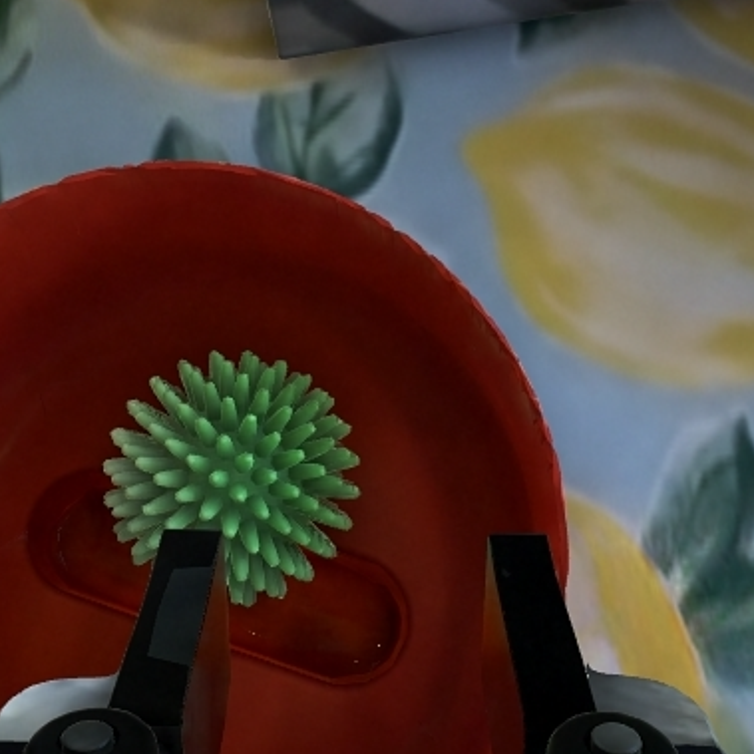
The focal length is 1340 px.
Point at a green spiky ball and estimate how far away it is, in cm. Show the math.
Location: (255, 486)
Edge pixels: (119, 427), (349, 518)
Size in pixels = √((349 - 119)² + (518 - 427)²) = 247 px
True size ≈ 4.3 cm
Depth = focal length · true size / size in pixels = 1340 · 4.3 / 247 = 23.3 cm
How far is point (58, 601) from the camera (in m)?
0.248
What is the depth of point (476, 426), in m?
0.248
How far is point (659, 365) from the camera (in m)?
0.274
